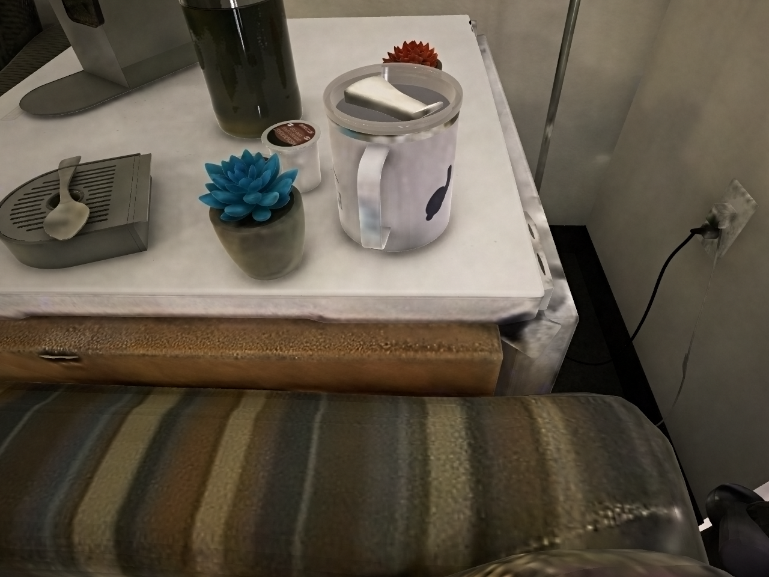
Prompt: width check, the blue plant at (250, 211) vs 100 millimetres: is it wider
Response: no

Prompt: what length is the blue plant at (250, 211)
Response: Best guess, 86 millimetres.

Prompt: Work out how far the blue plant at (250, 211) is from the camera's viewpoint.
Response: Depth: 285 millimetres.

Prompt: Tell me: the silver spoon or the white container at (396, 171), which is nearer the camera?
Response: The white container, it seems.

